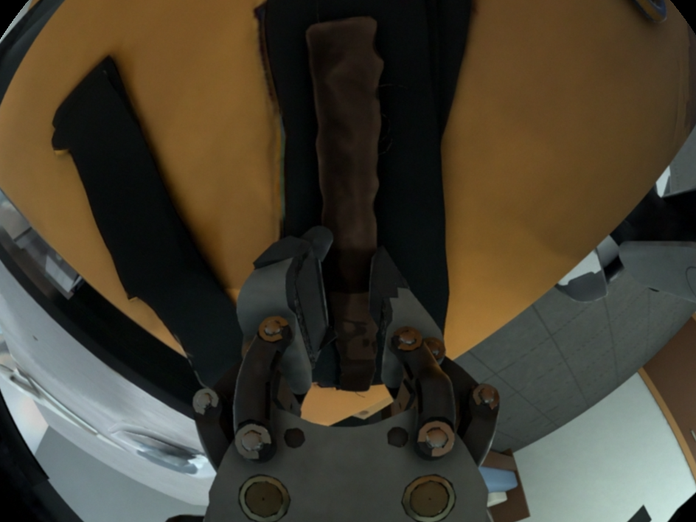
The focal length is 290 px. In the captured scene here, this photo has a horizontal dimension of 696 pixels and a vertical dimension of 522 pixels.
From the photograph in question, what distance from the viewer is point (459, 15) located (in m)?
0.084

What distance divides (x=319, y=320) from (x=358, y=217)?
0.154 feet

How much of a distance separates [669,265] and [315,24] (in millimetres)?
649

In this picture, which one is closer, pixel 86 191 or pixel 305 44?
pixel 305 44

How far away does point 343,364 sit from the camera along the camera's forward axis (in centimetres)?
18.0

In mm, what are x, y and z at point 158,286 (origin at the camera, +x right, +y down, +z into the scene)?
(-122, 16, 156)

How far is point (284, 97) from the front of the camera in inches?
4.05

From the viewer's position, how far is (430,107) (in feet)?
0.343

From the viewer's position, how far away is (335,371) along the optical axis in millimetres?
192

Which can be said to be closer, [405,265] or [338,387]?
[405,265]

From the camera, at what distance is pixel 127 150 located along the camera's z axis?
0.111 meters

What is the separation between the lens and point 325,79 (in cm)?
9.6

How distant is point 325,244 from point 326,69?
6.8 cm

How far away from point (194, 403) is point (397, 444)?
0.061 metres

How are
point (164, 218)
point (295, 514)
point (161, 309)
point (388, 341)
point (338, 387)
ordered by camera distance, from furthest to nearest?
1. point (338, 387)
2. point (161, 309)
3. point (164, 218)
4. point (388, 341)
5. point (295, 514)

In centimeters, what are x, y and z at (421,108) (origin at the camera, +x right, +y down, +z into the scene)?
(3.0, -6.3, 10.5)

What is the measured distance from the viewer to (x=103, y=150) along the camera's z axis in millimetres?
109
